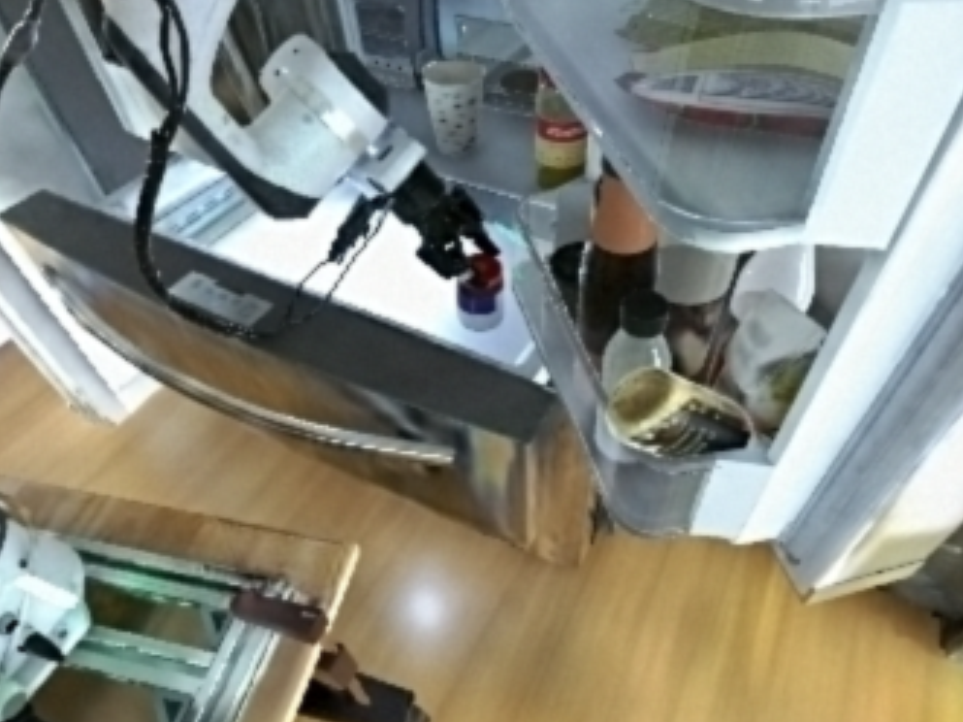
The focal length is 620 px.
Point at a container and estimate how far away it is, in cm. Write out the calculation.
Pixel: (688, 417)
Edge pixels: (678, 459), (702, 387)
Apparent size = √((702 − 678)² + (459 − 387)²) = 76 px
Physical size ≈ 4.9 cm
Distance from the camera = focal length × physical size / apparent size = 620 × 4.9 / 76 = 40.0 cm
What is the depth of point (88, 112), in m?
1.263
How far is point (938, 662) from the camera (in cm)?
124.0
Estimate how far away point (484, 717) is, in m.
1.206
